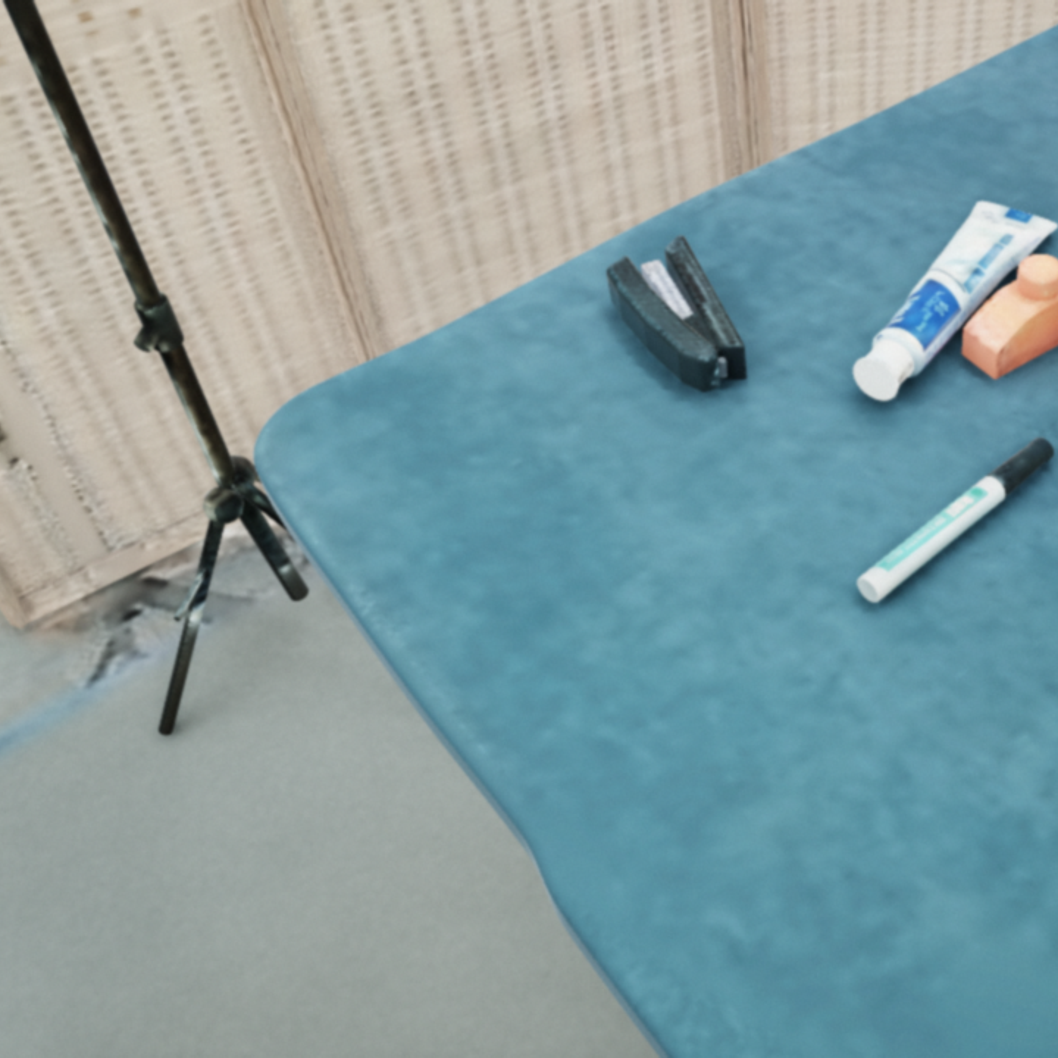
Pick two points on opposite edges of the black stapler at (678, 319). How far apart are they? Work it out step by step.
Actual span ≈ 5.6 cm
Opposite edges: (640, 341), (718, 298)
Span in pixels = √((718 - 640)² + (341 - 298)²) = 89 px
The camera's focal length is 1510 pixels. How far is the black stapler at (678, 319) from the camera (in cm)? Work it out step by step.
Distance = focal length · actual span / span in pixels = 1510 · 5.6 / 89 = 95.0 cm
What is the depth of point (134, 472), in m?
1.734
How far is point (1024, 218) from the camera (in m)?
0.988
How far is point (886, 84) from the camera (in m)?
1.886
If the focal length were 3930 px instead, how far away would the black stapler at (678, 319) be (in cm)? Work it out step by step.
Distance = focal length · actual span / span in pixels = 3930 · 5.6 / 89 = 247.3 cm
